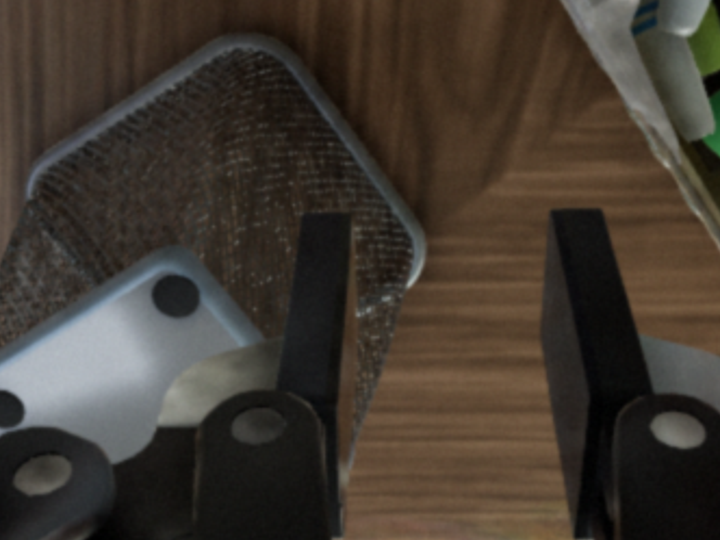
Distance between pixel [489, 482] and pixel [304, 241] please
Give it in centimeters. Format: JSON

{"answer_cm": 27.5}

I need to know: is pixel [432, 363] over 22 centimetres from the camera? Format: JSON

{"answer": true}

What depth does the camera see pixel [599, 270] at in centimeters? Format: JSON

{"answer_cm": 13.3}

Let me check the distance from pixel [419, 189] to pixel [393, 493]. Give it in centimeters. Format: JSON

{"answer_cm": 11.8}

